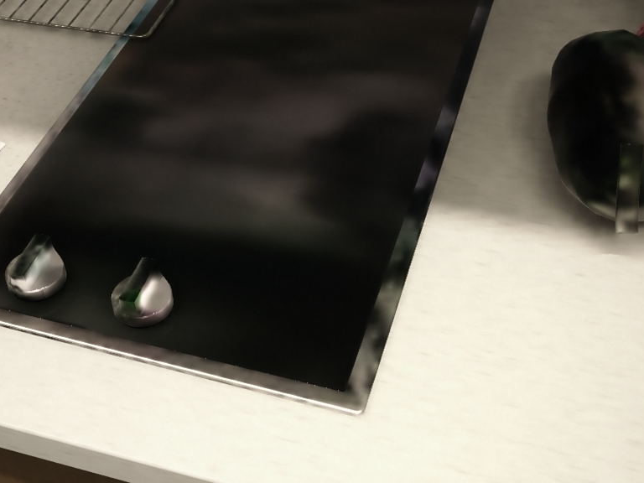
[request] Let me know the depth of the hob knob at pixel (x=45, y=270).
A. 0.998 m
B. 0.463 m
C. 1.466 m
D. 0.680 m
[reply] D.
[request] how far is it the wire rack at pixel (x=148, y=33) to the hob knob at pixel (x=45, y=270)
A. 0.186 m
B. 0.473 m
C. 0.296 m
D. 0.756 m
[reply] C.
[request] In this picture, how far from the camera is point (x=475, y=361)?
A. 0.415 m
B. 0.646 m
[reply] B.
[request] distance from camera to the black oval case at pixel (x=616, y=103)?
A. 6.697 m
B. 3.152 m
C. 0.698 m
D. 1.484 m
[reply] C.
[request] How distant is the black oval case at pixel (x=616, y=103) from point (x=475, y=361)?
A. 0.203 m
B. 0.059 m
C. 0.109 m
[reply] A.
[request] Compare the depth of point (x=470, y=148) and point (x=272, y=306). Which is farther?
A. point (x=470, y=148)
B. point (x=272, y=306)
[reply] A.
[request] Need the closer of the wire rack at pixel (x=148, y=33) and point (x=148, y=407) to the camera.
A. the wire rack at pixel (x=148, y=33)
B. point (x=148, y=407)
[reply] B.
[request] Could you estimate how far point (x=246, y=58) is from the camera?
A. 0.179 m
B. 0.873 m
C. 0.514 m
D. 0.303 m
[reply] B.
